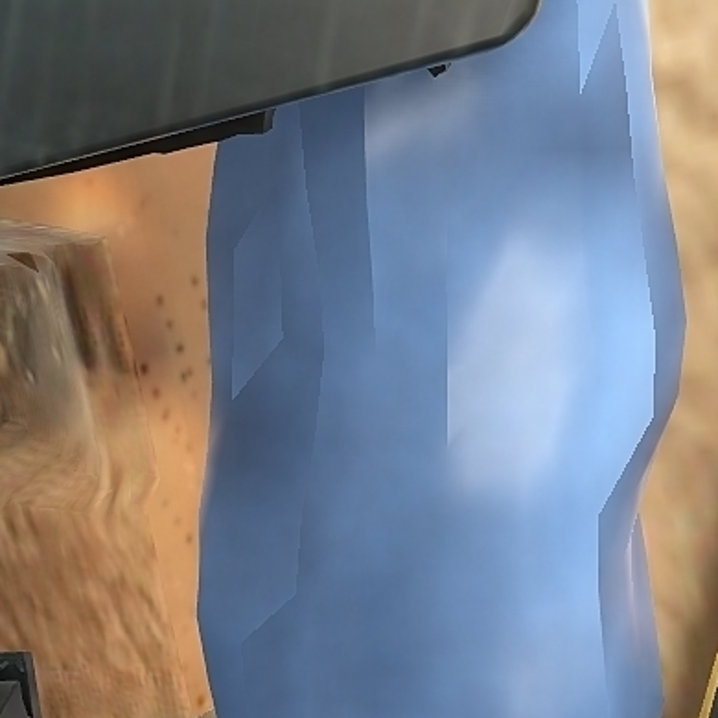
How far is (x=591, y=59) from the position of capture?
0.236 ft

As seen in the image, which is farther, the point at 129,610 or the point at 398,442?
the point at 129,610

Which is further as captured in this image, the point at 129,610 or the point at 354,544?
the point at 129,610

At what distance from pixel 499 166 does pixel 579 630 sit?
2.4 centimetres

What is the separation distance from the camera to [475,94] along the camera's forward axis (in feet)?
0.23

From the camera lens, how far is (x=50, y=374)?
290 millimetres

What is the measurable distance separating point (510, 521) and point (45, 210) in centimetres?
17.9

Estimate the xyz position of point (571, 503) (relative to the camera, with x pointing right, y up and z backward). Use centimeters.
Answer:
(1.1, -0.7, -7.5)

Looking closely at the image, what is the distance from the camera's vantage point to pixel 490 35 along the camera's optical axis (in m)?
0.06

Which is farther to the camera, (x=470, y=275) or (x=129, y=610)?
(x=129, y=610)

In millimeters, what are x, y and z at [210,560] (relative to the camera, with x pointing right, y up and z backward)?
(-8, -11, -82)

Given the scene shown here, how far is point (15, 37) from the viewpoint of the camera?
0.06 meters

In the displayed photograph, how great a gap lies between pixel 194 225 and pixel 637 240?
0.650 ft

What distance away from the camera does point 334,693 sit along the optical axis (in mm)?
78

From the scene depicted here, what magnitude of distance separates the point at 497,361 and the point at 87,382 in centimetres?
19.9

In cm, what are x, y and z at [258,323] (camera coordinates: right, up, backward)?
(-0.5, 0.2, -7.9)

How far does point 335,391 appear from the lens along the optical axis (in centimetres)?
7.5

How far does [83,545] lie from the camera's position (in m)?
0.27

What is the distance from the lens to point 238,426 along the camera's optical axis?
8.1cm

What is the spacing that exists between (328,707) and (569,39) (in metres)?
0.04
